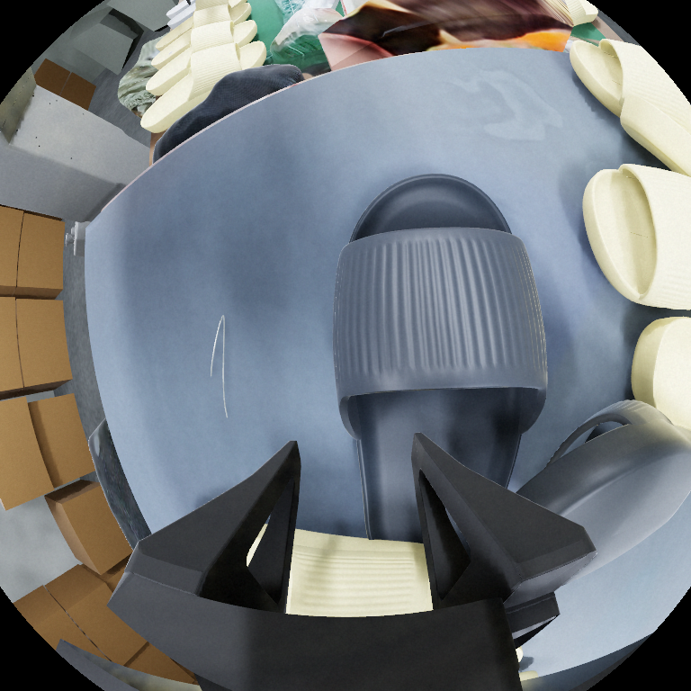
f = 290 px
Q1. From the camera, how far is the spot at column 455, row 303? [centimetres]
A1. 10.8 centimetres

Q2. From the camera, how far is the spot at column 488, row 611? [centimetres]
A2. 2.7 centimetres

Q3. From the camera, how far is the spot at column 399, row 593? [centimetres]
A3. 11.2 centimetres

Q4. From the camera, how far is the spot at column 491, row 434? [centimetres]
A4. 14.9 centimetres

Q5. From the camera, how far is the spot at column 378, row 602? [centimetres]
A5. 11.0 centimetres

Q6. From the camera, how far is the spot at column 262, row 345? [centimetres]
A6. 20.5 centimetres

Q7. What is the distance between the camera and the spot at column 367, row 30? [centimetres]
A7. 15.6 centimetres

